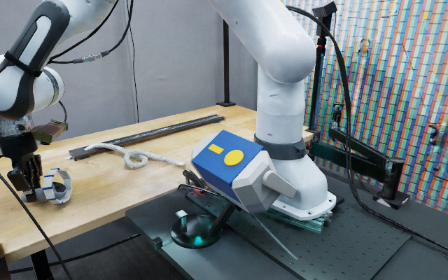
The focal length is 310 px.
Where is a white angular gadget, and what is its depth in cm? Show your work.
Location: (49, 194)
Edge pixels: (51, 202), (56, 168)
Apparent size = sqrt((56 - 51)^2 + (202 - 168)^2) = 34 px
Physical size ≈ 8.6 cm
Depth = focal length * physical size / apparent size = 310 * 8.6 / 34 = 78.4 cm
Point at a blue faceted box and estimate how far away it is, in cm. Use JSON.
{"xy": [220, 169], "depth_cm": 57.0}
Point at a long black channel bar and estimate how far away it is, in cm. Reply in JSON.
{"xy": [117, 141], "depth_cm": 117.6}
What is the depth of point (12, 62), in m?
0.59
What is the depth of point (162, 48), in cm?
154.3
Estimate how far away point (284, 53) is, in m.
0.56
